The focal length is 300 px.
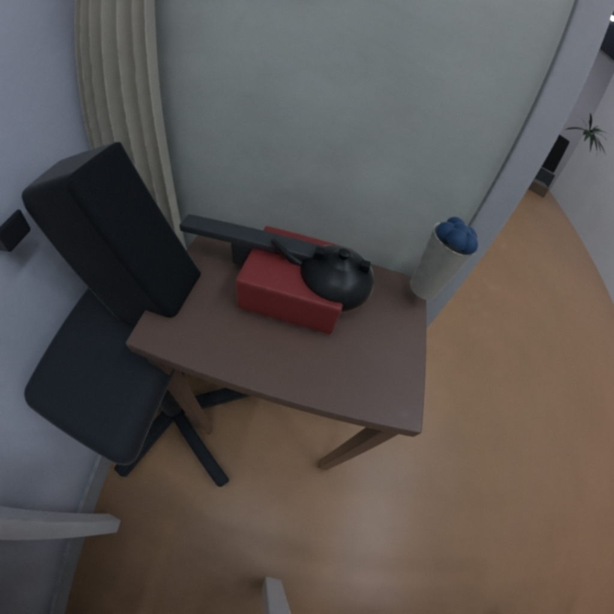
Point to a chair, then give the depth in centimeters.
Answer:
[86,393], 37.9 centimeters

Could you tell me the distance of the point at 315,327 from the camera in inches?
16.41

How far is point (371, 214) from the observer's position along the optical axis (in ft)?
1.546

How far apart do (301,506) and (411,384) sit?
0.605m

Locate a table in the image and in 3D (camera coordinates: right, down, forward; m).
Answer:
(387,380), at (0.110, 0.100, 0.396)

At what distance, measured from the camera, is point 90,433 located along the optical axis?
34.6cm

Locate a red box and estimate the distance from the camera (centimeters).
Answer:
(267, 294), 38.4 centimeters

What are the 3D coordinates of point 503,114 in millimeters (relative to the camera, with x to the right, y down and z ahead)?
(256, -252, 282)

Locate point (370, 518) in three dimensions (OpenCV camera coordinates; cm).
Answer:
(19.1, 63.3, 74.1)

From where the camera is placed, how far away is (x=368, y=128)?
1.181 feet

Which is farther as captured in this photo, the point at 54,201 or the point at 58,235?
the point at 58,235

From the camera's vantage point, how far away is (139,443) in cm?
38.2

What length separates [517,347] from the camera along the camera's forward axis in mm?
1210

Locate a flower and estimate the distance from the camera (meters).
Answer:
[461, 238], 0.341 meters

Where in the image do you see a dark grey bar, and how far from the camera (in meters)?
(223,229), 0.412 meters

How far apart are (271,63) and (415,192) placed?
28.0 centimetres

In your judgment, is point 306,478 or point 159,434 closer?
point 159,434

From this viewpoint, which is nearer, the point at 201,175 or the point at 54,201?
the point at 54,201

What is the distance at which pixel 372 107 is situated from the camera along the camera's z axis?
13.18 inches

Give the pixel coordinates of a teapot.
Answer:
(354, 281)

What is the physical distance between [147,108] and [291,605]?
115.5cm

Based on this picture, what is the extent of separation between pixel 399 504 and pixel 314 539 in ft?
0.931

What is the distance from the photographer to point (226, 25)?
270 mm
